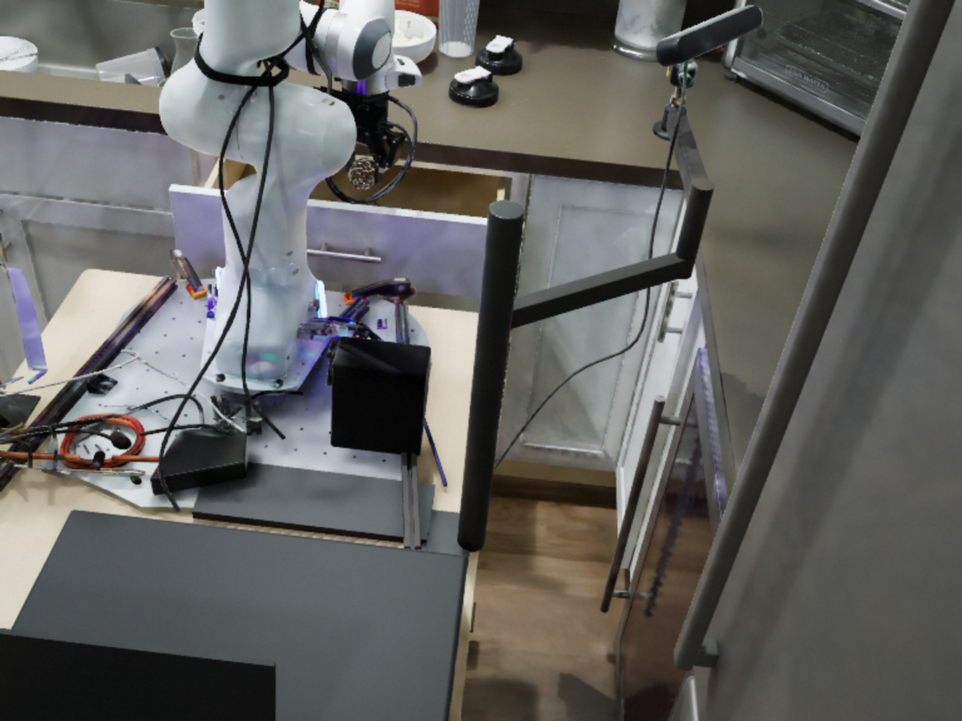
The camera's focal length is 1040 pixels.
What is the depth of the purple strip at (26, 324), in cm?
139.9
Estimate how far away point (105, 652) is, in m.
0.88
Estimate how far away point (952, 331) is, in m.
0.62
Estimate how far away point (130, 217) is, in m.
2.00
